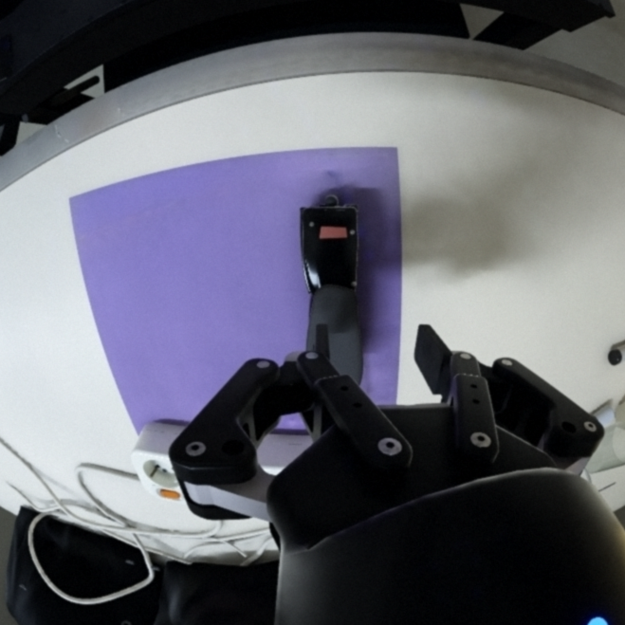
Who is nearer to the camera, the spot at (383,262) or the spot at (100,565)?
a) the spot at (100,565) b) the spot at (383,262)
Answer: b
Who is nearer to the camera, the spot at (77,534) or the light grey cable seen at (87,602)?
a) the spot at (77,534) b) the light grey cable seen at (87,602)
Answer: b
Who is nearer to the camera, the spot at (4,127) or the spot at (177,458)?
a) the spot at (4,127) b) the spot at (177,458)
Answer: b
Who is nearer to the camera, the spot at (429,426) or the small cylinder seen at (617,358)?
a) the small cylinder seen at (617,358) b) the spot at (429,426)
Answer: b
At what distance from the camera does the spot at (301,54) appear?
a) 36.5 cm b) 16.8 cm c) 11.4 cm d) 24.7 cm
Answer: b
